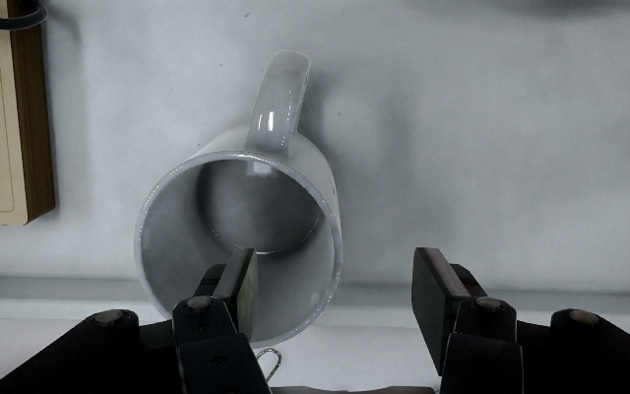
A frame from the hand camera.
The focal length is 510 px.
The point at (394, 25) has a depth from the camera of 265 mm.
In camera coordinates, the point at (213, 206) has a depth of 282 mm.
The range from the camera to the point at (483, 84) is 272 mm.
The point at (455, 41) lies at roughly 267 mm from the camera.
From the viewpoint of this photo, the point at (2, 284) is 292 mm away.
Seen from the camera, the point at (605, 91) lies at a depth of 272 mm.
